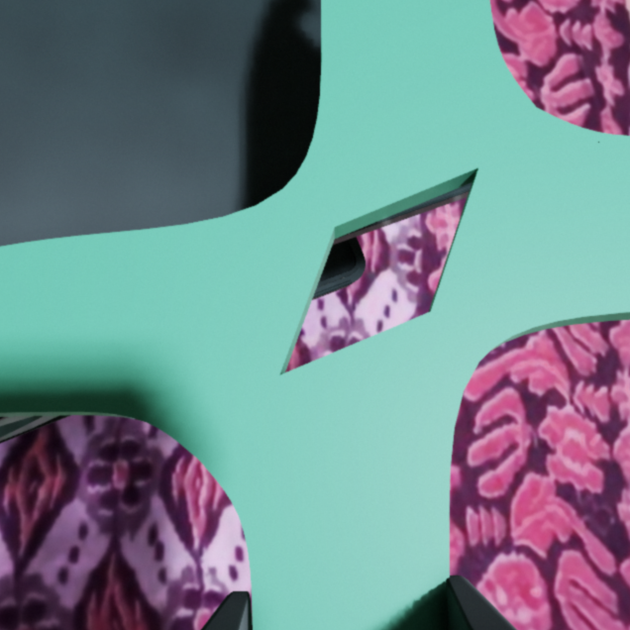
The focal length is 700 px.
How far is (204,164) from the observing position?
0.179 meters

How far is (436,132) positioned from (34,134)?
0.326ft

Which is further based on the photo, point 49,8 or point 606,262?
point 49,8

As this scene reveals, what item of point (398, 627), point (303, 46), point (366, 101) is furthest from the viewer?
point (303, 46)

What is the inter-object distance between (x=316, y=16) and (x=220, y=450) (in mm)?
139

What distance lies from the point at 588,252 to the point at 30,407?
0.304 ft

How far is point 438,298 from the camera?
113 mm

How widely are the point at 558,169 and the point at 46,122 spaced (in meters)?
0.118

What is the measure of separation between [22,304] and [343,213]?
2.15 inches

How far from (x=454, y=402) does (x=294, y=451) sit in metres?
0.026

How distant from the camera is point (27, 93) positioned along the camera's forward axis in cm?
16.8

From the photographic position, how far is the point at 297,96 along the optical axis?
0.192 m

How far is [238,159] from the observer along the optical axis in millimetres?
182

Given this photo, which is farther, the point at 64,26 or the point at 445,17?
the point at 64,26

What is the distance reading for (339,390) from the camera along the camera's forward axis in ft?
0.360

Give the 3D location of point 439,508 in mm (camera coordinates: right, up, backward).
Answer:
(19, -29, -105)

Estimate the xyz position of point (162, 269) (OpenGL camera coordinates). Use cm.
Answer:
(-2.5, 0.7, -11.5)

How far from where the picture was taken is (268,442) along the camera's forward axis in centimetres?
10.8

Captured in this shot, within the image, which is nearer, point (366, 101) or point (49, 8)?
point (366, 101)

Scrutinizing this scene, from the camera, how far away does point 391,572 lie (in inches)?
4.06

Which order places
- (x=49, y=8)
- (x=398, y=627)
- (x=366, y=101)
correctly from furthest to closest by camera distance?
(x=49, y=8), (x=366, y=101), (x=398, y=627)

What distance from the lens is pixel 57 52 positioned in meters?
0.172

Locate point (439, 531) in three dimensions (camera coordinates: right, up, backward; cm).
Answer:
(1.9, -3.2, -10.4)
